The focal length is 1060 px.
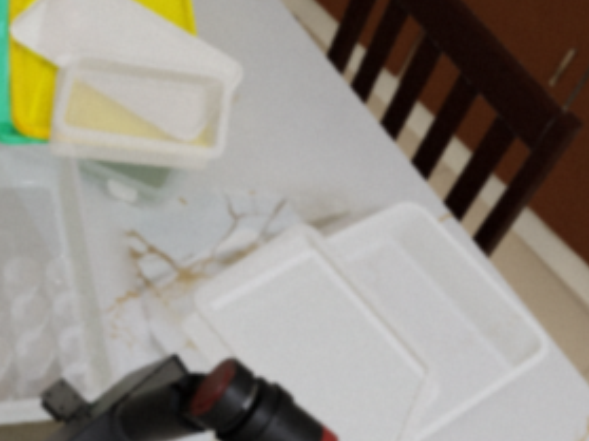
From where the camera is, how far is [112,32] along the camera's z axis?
1.287m

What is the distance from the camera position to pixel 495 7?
239.0 cm

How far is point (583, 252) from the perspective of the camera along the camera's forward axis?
245.9 cm

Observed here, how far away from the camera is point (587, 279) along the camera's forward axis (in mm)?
2503

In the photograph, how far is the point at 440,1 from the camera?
1.471m

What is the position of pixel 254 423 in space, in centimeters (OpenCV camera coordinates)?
(-2.7, 13.7, 71.2)

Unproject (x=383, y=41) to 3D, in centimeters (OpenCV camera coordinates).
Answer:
(13.1, -26.9, 159.8)

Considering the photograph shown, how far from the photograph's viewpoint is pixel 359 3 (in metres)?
1.604

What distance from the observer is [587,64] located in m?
2.270

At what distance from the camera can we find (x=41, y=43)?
123.1cm
